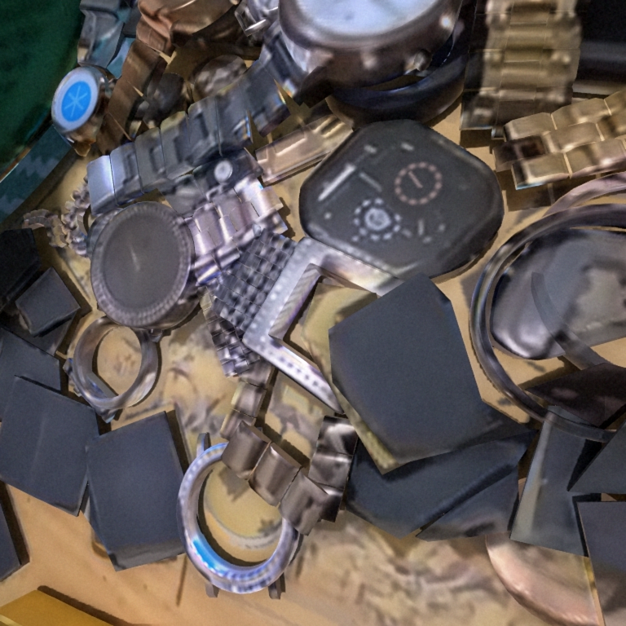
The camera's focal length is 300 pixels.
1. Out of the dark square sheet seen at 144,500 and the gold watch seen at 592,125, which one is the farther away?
dark square sheet
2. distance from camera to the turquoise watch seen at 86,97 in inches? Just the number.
4.7
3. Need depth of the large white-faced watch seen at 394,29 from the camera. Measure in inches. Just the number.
2.8
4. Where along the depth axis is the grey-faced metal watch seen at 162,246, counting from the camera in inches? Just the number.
3.8
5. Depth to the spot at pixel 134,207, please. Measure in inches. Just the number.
4.0
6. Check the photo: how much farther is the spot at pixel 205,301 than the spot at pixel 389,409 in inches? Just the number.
1.2
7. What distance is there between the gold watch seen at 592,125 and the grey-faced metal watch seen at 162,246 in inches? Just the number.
4.6
